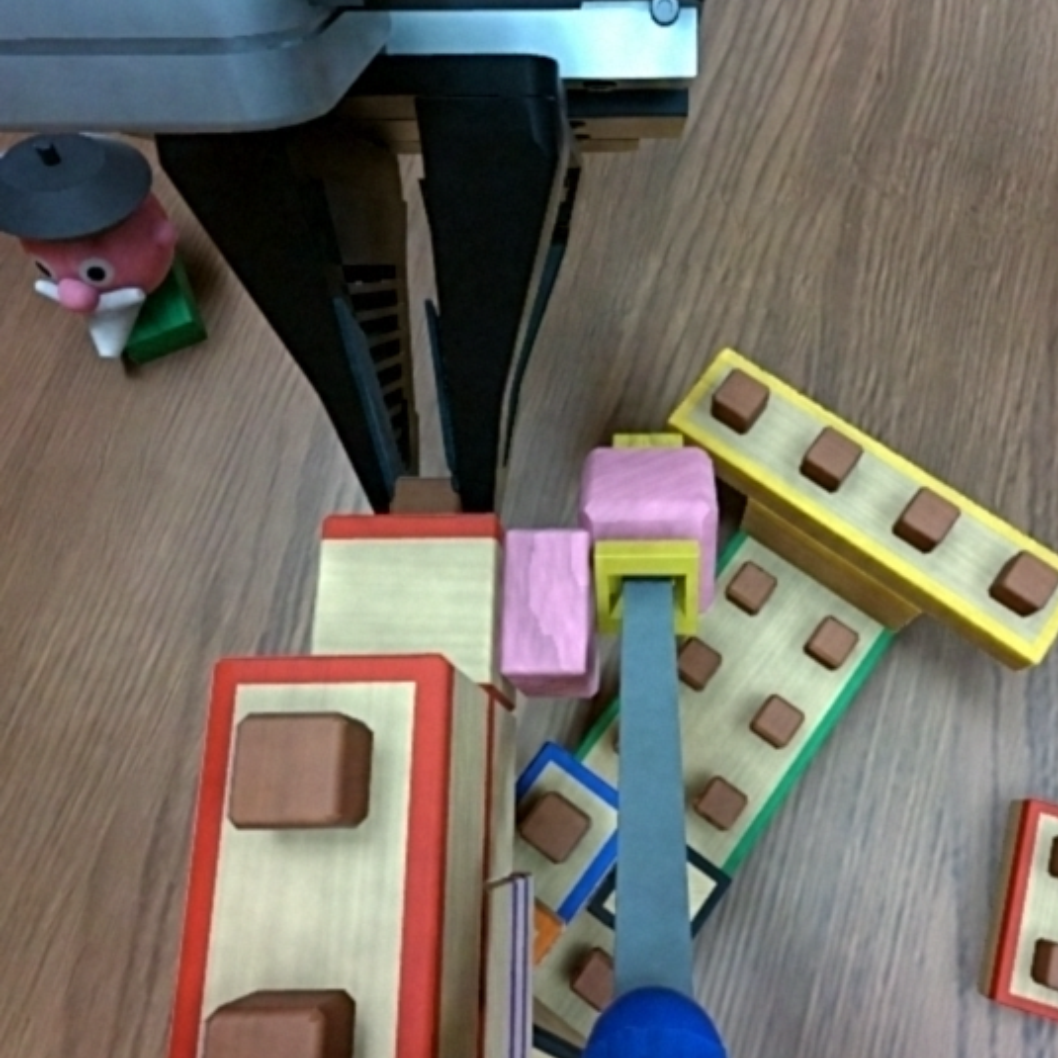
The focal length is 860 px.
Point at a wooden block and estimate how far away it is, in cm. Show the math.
Location: (770, 538)
Edge pixels: (745, 514), (908, 622)
Size in the image = √((908 − 745)² + (622 − 514)²) = 196 px
Physical size ≈ 6.3 cm
Distance = focal length × physical size / size in the image = 860 × 6.3 / 196 = 27.6 cm
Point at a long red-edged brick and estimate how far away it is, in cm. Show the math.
Location: (291, 859)
Edge pixels: (182, 935), (480, 945)
Size in the image = √((480 − 182)² + (945 − 935)²) = 298 px
Physical size ≈ 4.0 cm
Distance = focal length × physical size / size in the image = 860 × 4.0 / 298 = 11.5 cm
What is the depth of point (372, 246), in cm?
15.7
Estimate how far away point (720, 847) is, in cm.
27.5
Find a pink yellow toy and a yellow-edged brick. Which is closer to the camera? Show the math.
Pink yellow toy: pixel (542, 621), depth ≈ 15.0 cm
Yellow-edged brick: pixel (726, 414), depth ≈ 25.3 cm
Compare the depths: 15.0 < 25.3
Closer: pink yellow toy
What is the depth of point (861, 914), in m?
0.29
